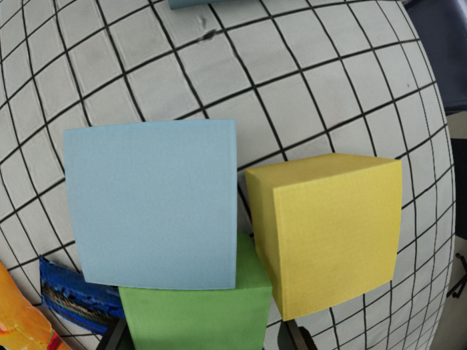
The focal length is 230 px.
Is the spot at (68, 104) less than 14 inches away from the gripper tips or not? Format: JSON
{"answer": true}
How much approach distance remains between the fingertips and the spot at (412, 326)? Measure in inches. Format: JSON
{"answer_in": 2.1}
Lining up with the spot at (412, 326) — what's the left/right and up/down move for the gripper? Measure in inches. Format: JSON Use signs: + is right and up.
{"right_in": 11.7, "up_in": -5.4}
